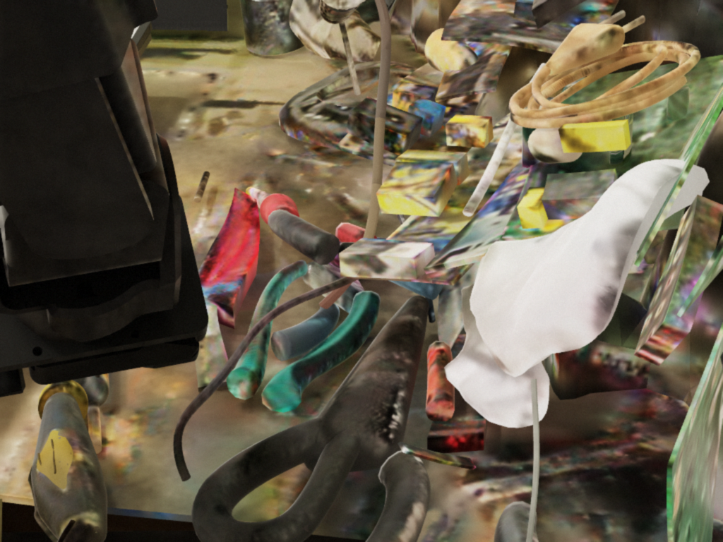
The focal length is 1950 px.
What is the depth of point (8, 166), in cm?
59.4
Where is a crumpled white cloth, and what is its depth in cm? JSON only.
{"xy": [536, 283], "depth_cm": 81.8}
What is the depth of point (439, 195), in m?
0.93
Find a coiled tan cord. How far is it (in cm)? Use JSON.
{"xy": [591, 58], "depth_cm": 93.0}
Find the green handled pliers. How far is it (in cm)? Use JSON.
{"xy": [320, 363], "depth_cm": 98.5}
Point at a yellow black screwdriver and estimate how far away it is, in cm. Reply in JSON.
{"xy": [58, 487], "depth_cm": 87.4}
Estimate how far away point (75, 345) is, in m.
0.79
